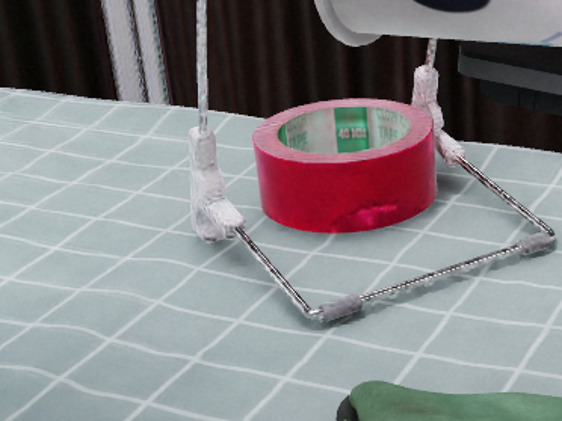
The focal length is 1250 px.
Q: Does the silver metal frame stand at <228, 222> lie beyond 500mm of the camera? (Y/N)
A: Y.
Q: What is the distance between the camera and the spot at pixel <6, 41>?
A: About 1183mm.
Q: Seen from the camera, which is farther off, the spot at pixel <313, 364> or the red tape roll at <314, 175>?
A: The red tape roll at <314, 175>.
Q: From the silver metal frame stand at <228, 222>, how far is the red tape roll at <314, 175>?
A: About 56mm.
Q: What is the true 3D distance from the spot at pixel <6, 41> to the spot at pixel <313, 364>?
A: About 706mm.
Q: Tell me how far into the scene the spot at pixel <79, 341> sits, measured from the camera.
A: About 605mm.
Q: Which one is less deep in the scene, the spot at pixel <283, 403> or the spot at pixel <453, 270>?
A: The spot at pixel <283, 403>.
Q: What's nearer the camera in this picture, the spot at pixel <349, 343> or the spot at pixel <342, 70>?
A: The spot at pixel <349, 343>.
